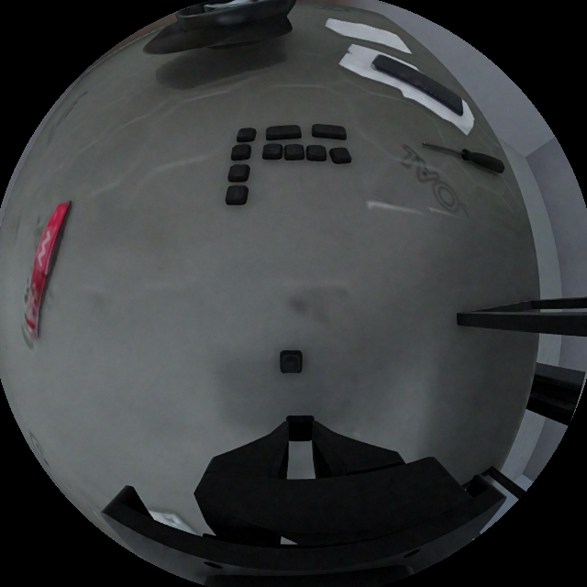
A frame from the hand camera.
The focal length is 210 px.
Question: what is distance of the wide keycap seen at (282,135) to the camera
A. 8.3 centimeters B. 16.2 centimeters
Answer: B

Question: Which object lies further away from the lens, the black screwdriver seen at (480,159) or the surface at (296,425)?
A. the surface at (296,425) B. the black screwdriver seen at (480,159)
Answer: B

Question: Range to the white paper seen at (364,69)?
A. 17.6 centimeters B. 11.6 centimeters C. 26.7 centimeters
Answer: A

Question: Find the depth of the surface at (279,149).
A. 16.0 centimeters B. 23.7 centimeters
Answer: A

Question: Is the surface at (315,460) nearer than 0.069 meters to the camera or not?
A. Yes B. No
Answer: B

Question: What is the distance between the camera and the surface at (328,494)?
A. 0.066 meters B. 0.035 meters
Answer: B

